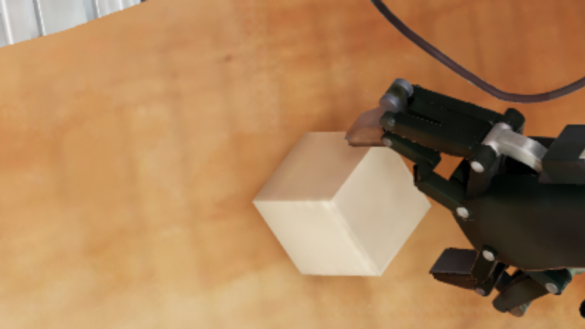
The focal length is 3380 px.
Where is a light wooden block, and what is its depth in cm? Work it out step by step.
Location: (335, 203)
Edges: (282, 161), (398, 250)
Size in pixels = sqrt((398 - 282)**2 + (250 - 161)**2) = 146 px
Physical size ~ 8.6 cm
Distance from the camera = focal length * physical size / size in pixels = 3380 * 8.6 / 146 = 199.1 cm
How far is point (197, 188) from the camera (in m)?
1.89
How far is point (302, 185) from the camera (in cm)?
190.2
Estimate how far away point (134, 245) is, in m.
1.85
